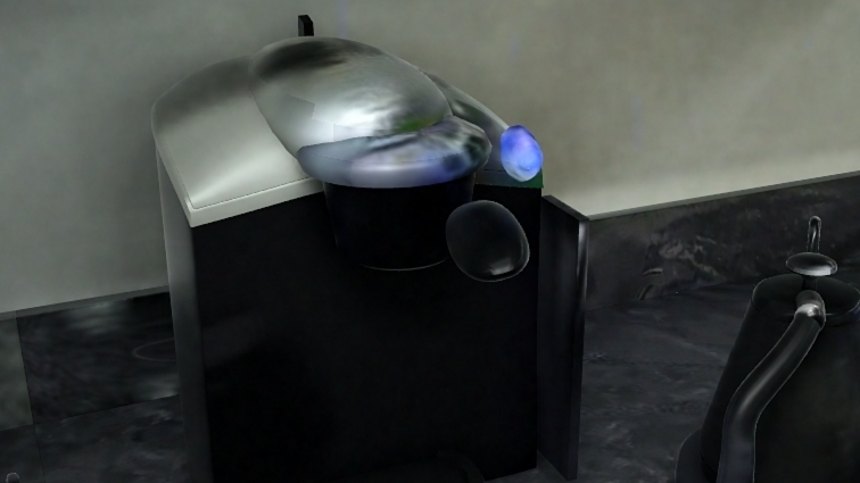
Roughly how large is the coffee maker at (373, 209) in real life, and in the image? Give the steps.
Actual span: about 30.8 cm
Edges: (356, 42), (400, 464)
Span in the image = sqrt((400 - 356)^2 + (464 - 42)^2) = 424 px
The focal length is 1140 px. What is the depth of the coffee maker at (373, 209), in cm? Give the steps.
Distance = focal length * actual span / span in the image = 1140 * 30.8 / 424 = 82.8 cm
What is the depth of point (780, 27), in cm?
119.5
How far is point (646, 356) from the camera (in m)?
1.081
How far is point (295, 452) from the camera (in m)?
0.805
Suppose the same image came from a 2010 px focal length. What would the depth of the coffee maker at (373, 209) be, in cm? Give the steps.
Distance = focal length * actual span / span in the image = 2010 * 30.8 / 424 = 146.0 cm
